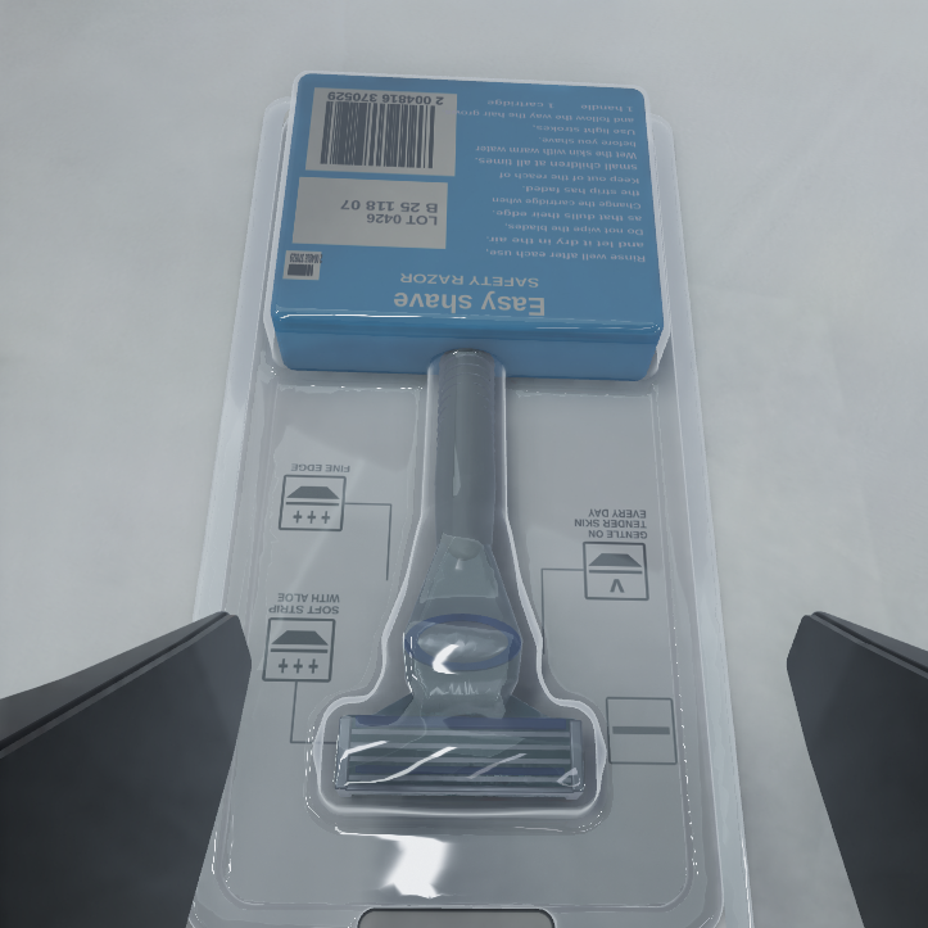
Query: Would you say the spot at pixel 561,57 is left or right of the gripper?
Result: Hmm, right.
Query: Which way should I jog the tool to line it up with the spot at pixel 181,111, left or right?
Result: Pretty sure it's left.
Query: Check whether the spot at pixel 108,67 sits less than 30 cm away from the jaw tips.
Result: Yep.
